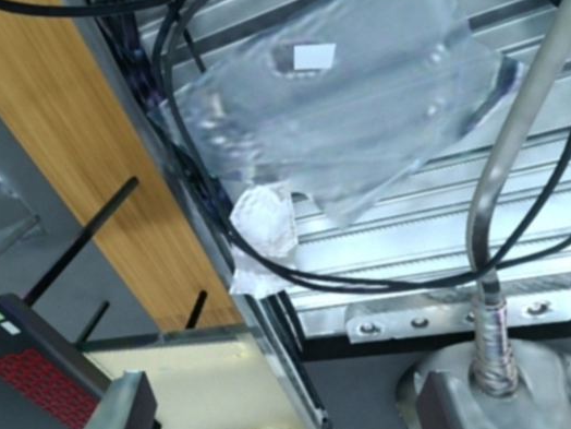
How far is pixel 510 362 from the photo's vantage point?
0.272 m

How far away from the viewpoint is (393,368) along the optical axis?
1.112 feet

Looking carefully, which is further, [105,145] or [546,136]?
[105,145]

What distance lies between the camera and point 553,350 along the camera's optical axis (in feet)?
0.970

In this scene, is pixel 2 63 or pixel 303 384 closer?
pixel 303 384

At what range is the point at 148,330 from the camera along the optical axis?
1.643 meters

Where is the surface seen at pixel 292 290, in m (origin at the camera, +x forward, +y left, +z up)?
(0.344, -0.006, -0.071)

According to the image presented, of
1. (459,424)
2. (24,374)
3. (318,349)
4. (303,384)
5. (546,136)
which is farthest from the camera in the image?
(24,374)

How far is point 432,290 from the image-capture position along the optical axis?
0.335m

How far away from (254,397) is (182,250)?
90.9 centimetres

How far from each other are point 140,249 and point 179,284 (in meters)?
0.207

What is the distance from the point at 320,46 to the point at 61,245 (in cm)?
150.8

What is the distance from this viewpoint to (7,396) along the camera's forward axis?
55.2 centimetres

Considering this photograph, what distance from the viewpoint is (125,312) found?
1592mm

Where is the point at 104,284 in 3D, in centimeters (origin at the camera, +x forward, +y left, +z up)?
(150.5, 74.9, -28.8)

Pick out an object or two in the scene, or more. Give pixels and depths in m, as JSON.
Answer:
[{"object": "clear plastic bag", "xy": [363, 52], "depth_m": 0.211}, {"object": "black cable", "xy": [560, 166], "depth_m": 0.202}]

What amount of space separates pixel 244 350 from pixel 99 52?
0.353 metres

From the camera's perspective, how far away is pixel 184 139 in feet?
0.776
